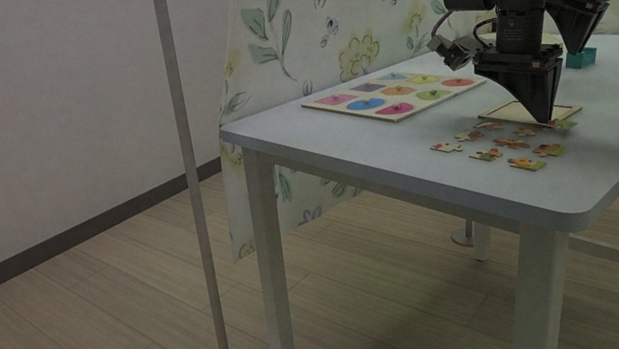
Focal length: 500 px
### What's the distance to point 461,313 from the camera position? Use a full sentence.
From the look of it, point 461,313 is 5.1 ft from the camera.

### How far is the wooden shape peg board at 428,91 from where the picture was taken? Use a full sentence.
The picture puts the wooden shape peg board at 428,91 at a depth of 3.2 ft.

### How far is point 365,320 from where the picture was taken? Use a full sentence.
Point 365,320 lies at roughly 5.0 ft from the camera.

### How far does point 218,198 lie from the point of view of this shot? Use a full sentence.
From where the picture was taken, point 218,198 is about 7.9 ft away.

